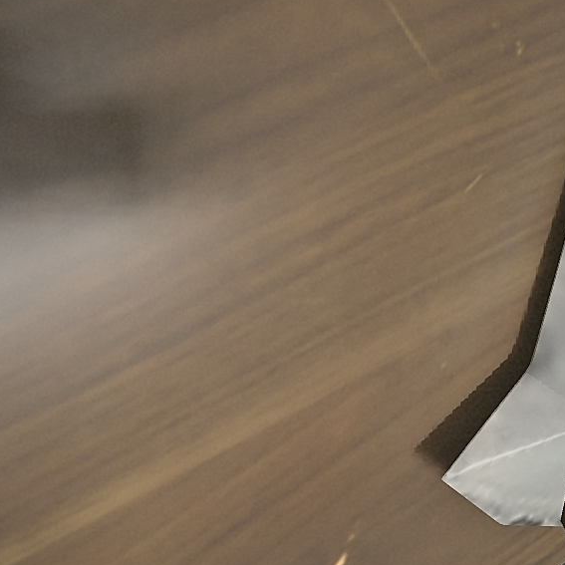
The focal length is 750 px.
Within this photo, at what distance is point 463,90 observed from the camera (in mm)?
188

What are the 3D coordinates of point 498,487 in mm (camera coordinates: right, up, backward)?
(60, -57, -208)

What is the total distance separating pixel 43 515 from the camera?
16.5 centimetres

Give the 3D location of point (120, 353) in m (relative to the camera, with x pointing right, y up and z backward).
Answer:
(-0.035, -0.015, -0.163)

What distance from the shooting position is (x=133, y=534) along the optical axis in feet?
0.579

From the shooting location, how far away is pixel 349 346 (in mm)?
192

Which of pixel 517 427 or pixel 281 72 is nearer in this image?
pixel 281 72

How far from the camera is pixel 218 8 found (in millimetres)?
154

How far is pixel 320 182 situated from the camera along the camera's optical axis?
0.176m

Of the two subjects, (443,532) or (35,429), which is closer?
(35,429)

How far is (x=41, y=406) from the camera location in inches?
6.23

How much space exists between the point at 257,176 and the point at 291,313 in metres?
0.035

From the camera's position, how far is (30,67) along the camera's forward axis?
14.1 centimetres

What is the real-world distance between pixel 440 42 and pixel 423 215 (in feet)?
0.140

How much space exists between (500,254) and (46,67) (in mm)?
129

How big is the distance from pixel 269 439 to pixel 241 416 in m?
0.011

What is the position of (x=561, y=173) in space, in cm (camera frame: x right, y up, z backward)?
(7.9, 3.1, -21.1)

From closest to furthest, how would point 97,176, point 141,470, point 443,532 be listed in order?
point 97,176 < point 141,470 < point 443,532

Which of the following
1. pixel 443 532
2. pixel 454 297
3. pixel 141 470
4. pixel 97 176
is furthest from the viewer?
pixel 443 532

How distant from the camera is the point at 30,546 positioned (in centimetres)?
16.5

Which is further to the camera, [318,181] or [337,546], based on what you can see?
[337,546]

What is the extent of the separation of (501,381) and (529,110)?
0.078 m

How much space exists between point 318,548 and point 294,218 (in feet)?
0.304
